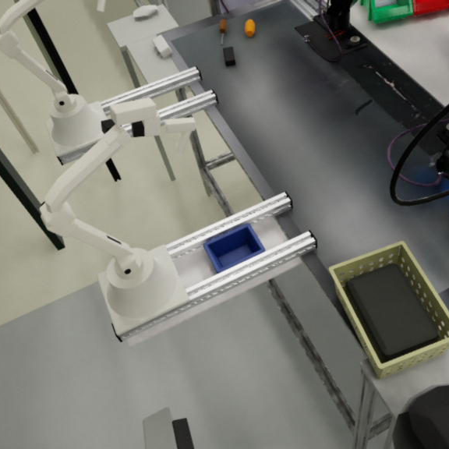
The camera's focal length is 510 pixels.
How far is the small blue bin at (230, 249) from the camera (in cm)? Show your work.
Real size ≈ 11.1 cm
Edges: (209, 258), (257, 236)
Size in pixels = √((257 − 209)² + (258 − 236)²) = 53 px
Depth = focal length × real size / size in pixels = 510 × 11.1 / 53 = 106.8 cm
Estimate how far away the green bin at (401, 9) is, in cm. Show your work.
Real size ≈ 13.3 cm
Edges: (367, 12), (412, 12)
Size in pixels = 412 − 367 = 45 px
Depth = focal length × real size / size in pixels = 510 × 13.3 / 45 = 150.7 cm
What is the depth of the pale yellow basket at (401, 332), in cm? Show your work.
Real size ≈ 21.2 cm
Edges: (369, 252), (423, 361)
Size in pixels = √((423 − 369)² + (361 − 252)²) = 122 px
Depth = focal length × real size / size in pixels = 510 × 21.2 / 122 = 88.6 cm
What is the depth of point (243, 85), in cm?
142.6
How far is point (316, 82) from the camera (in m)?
1.407
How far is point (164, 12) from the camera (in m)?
1.695
